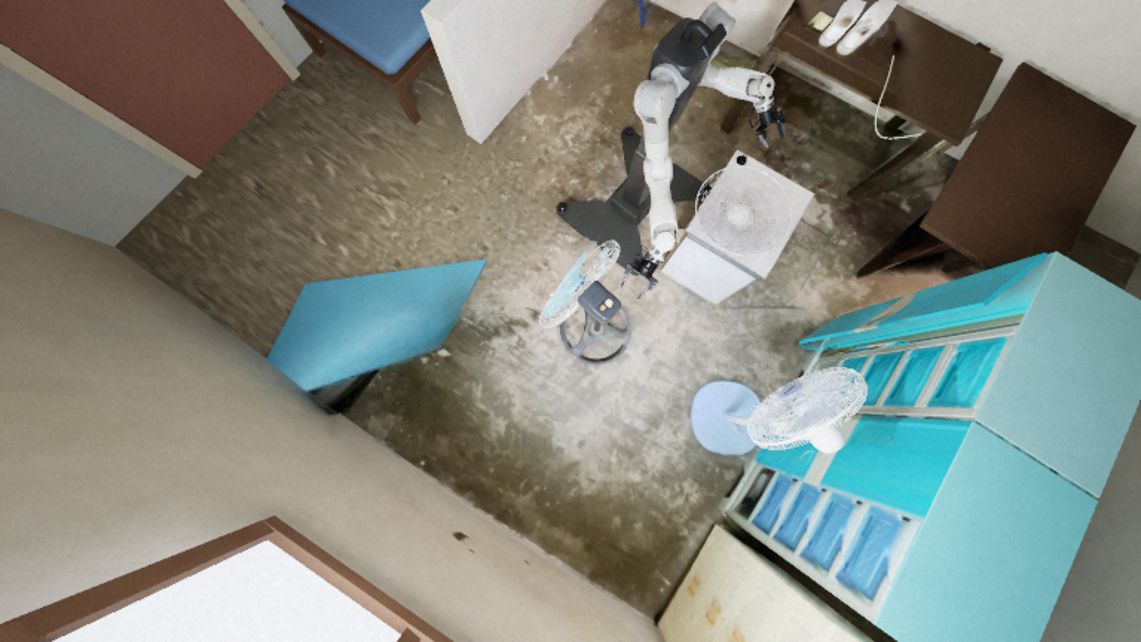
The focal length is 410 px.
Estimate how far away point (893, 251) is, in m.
2.32
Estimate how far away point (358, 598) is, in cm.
111.3
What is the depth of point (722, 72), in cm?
180.1
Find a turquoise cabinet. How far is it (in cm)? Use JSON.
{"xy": [999, 278], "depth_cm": 148.7}
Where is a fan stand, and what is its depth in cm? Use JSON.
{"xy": [600, 312], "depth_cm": 158.1}
